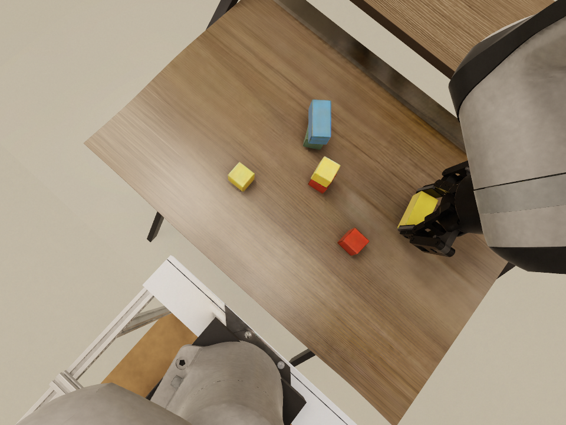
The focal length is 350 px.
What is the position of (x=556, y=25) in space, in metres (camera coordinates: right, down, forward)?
(0.143, -0.098, 0.191)

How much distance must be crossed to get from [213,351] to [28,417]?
0.32 metres

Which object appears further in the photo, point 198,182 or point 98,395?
point 198,182

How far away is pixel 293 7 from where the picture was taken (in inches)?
24.59

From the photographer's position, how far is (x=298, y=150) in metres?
0.57

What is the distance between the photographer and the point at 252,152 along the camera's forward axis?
561 mm

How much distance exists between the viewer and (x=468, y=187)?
403 mm

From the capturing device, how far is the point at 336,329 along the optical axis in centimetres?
52.2

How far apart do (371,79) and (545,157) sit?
0.44 m

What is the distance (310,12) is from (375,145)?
0.27 m

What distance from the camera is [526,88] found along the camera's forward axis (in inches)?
8.97

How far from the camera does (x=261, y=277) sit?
20.59 inches

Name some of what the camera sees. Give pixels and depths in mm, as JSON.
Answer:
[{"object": "yellow cube", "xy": [320, 177], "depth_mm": 509}, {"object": "red cube", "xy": [359, 240], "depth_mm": 523}, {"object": "blue bar", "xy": [323, 109], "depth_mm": 527}]

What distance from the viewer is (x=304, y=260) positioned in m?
0.54

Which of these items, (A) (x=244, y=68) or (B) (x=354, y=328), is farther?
(A) (x=244, y=68)

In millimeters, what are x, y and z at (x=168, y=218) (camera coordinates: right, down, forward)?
(-176, 9, 523)

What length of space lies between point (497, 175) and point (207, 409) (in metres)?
0.28

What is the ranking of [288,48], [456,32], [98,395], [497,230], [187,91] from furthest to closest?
1. [288,48]
2. [187,91]
3. [456,32]
4. [497,230]
5. [98,395]
